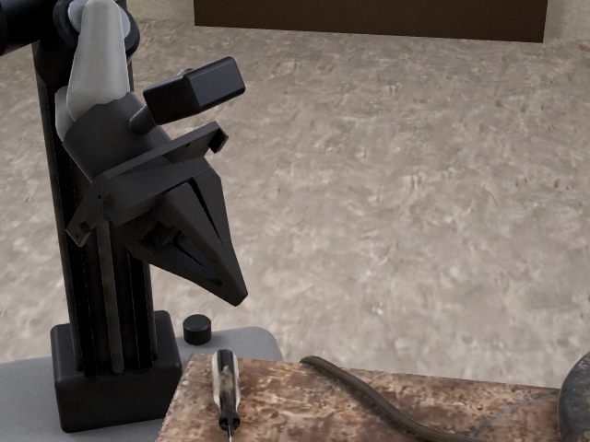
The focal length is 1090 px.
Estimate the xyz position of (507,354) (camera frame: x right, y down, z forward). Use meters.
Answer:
(0.360, 0.227, 1.840)

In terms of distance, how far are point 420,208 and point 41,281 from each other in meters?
0.78

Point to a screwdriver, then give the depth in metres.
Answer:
(229, 395), 0.709 metres

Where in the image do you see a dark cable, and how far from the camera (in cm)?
[356,380], 73.3 cm

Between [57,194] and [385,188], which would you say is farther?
[385,188]

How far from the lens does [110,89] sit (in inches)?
26.13

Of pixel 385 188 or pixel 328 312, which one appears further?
pixel 385 188

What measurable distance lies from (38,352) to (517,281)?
2.882 feet

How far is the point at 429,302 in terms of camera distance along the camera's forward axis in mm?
1974

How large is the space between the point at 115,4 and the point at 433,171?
5.791 ft

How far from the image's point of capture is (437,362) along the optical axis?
5.986 feet

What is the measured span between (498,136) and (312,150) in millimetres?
442

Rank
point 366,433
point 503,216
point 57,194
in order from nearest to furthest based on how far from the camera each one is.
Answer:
point 366,433 → point 57,194 → point 503,216

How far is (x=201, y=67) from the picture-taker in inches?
23.53

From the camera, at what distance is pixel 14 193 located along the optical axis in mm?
2328

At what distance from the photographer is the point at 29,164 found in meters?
2.44

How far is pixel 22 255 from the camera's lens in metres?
2.12

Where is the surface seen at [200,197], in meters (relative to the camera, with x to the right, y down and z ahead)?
(-0.057, -0.014, 0.653)

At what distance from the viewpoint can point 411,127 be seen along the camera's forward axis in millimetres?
2594
